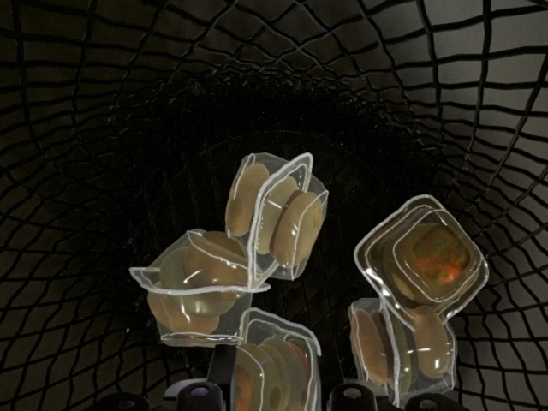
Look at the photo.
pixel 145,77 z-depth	17.8 centimeters
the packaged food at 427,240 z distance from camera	16.0 centimeters
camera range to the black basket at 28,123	11.5 centimeters
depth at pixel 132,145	18.1 centimeters
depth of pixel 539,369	20.6 centimeters
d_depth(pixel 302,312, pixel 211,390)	6.2 centimeters
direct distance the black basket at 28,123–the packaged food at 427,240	11.6 centimeters
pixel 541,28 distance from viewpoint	17.1 centimeters
